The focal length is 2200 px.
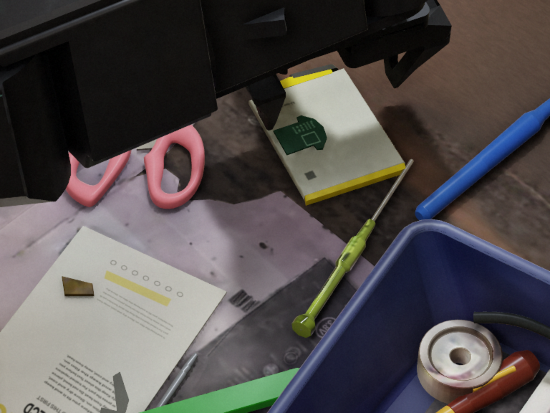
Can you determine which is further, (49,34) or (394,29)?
(394,29)

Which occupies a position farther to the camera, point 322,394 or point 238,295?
point 238,295

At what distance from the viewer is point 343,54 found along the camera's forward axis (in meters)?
1.353

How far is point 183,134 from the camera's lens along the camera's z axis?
143.2 centimetres

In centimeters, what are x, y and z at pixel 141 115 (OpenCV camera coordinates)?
(-7.0, -4.7, 115.4)

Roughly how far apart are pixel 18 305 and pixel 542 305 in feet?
1.051

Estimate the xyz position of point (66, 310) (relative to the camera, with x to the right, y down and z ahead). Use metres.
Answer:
(-0.128, 0.064, 1.351)

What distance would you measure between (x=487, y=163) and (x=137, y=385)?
10.80 inches

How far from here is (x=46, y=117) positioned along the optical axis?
112.8 cm

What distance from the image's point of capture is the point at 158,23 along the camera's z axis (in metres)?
1.131

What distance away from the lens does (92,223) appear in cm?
139.7

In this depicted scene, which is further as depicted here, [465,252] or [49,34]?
[465,252]

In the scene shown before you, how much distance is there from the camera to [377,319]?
128.8cm

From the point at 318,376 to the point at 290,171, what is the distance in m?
0.208

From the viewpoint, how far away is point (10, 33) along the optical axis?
1.093 m

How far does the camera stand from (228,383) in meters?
1.322

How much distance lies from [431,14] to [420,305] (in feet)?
0.602
